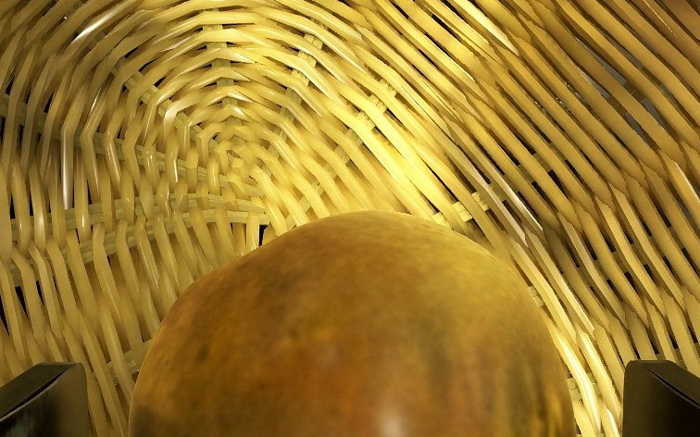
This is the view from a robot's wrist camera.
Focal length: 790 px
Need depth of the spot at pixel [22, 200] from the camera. approximately 15.5 cm
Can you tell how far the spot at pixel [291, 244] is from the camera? approximately 10.8 cm
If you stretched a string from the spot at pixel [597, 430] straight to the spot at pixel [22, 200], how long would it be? approximately 12.1 cm
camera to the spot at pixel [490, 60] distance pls approximately 15.6 cm
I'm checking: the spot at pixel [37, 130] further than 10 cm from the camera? yes
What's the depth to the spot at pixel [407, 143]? approximately 16.7 cm
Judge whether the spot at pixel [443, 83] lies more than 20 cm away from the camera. no
